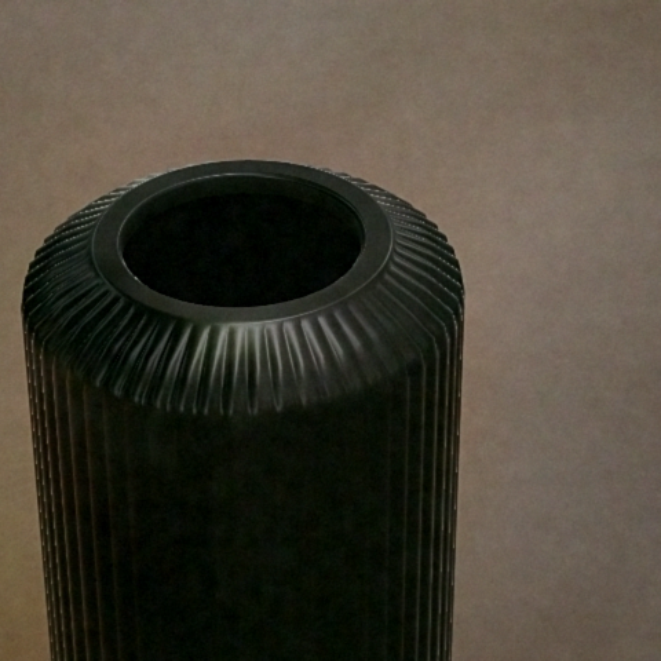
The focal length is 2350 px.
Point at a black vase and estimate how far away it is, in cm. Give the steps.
Pixel: (204, 376)
Edges: (29, 409), (461, 409)
Size in pixels = 461 - 29 = 432 px
Actual size: about 8.8 cm
Distance = focal length * actual size / size in pixels = 2350 * 8.8 / 432 = 47.9 cm
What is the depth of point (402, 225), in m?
0.486
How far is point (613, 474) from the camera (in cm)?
74.9
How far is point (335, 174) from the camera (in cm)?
50.6
